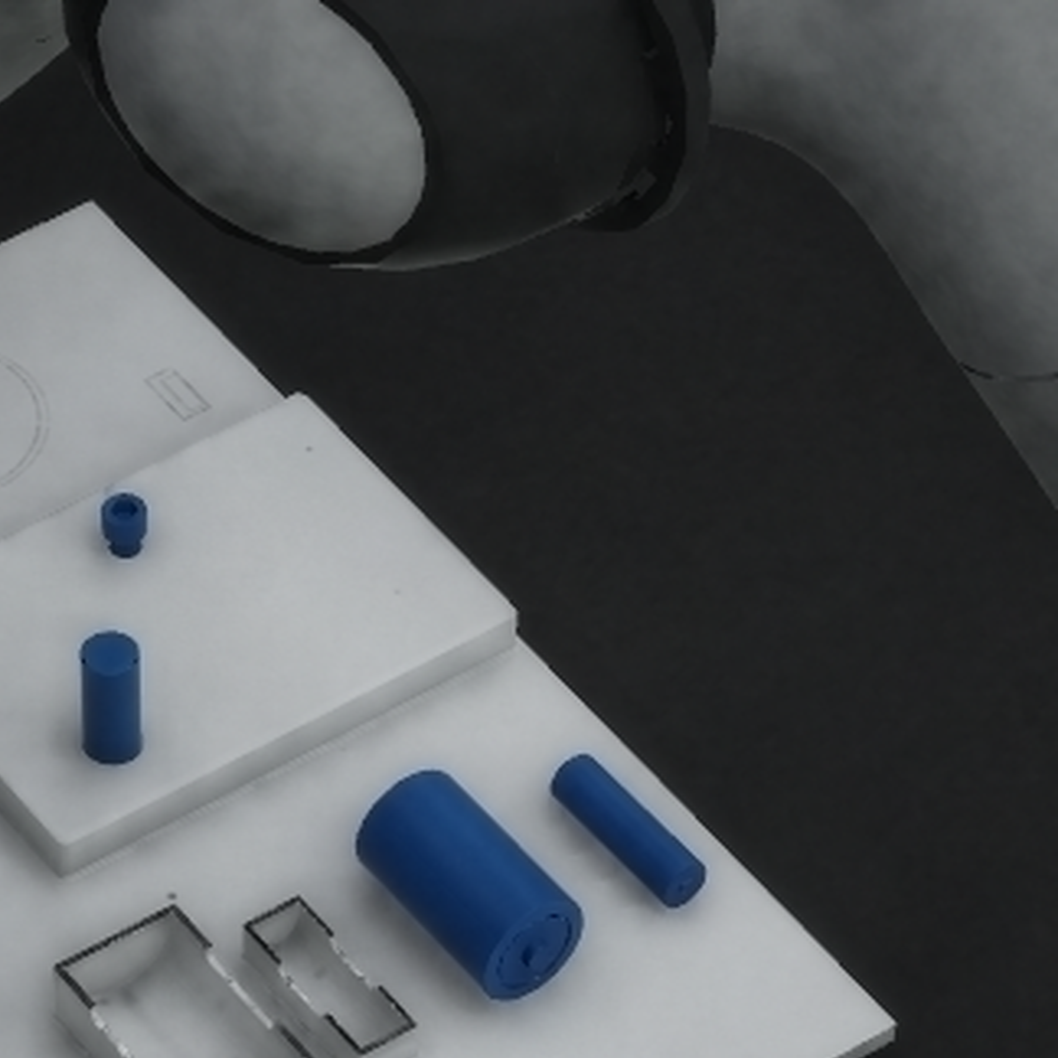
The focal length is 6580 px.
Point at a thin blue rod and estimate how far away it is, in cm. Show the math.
Position in the image: (589, 795)
Edge pixels: (562, 764), (695, 897)
Apparent span = √((695 − 562)² + (897 − 764)²) = 188 px
Physical span ≈ 5.2 cm
Depth = focal length × physical span / apparent span = 6580 × 5.2 / 188 = 182.0 cm
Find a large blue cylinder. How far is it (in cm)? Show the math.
Position in the image: (524, 922)
Edge pixels: (380, 797), (556, 973)
Apparent span = √((556 − 380)² + (973 − 797)²) = 249 px
Physical span ≈ 6.6 cm
Depth = focal length × physical span / apparent span = 6580 × 6.6 / 249 = 174.4 cm
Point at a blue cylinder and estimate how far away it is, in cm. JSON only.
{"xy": [119, 700], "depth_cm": 175.7}
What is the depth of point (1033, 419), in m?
1.20
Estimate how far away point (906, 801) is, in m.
1.79
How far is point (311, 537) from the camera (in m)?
1.83
